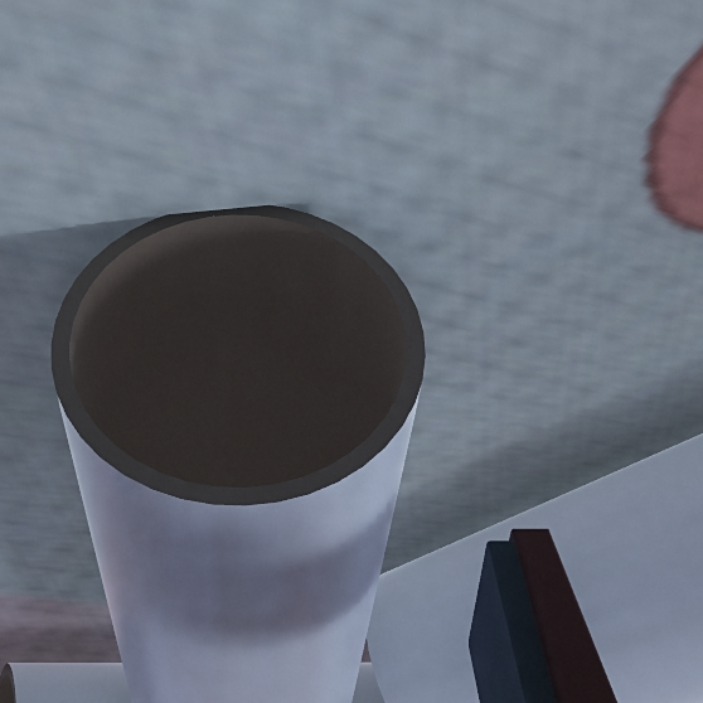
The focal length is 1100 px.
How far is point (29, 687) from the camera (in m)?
0.200
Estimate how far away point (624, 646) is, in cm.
17.6
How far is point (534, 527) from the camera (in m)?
0.193
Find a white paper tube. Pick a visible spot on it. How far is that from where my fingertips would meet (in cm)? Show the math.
Where the fingertips would meet: at (227, 556), depth ≈ 13.8 cm
White paper tube: at (232, 513), depth ≈ 10.8 cm
Forward = object depth - fingertip depth = 10.8 - 13.8 = -3.0 cm
Right of the fingertips ≈ 0.1 cm
Down from the fingertips ≈ -1.1 cm
Distance = sqrt(forward^2 + right^2 + down^2) = sqrt((-3.0)^2 + 0.1^2 + (-1.1)^2) = 3.2 cm
